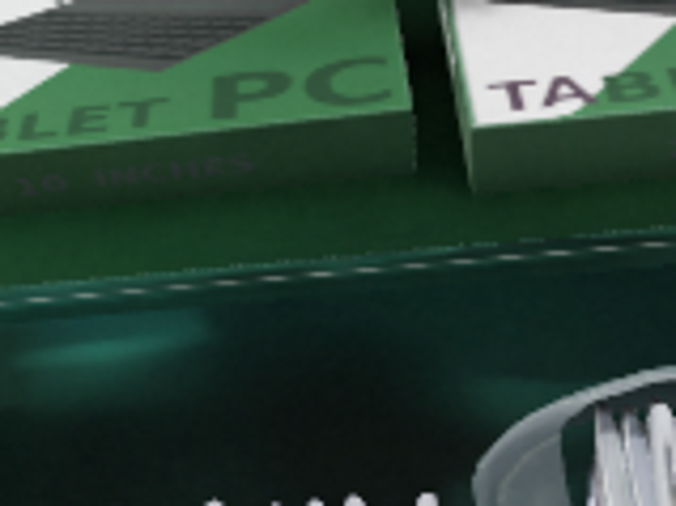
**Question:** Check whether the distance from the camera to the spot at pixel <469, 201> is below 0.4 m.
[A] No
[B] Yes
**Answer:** A

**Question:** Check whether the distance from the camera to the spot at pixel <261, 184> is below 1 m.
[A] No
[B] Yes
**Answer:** B

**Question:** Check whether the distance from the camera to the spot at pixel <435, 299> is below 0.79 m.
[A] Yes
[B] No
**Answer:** A

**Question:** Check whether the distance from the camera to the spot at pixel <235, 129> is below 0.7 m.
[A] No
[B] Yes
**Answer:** B

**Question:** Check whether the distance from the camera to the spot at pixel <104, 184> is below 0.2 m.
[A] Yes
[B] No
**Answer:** B

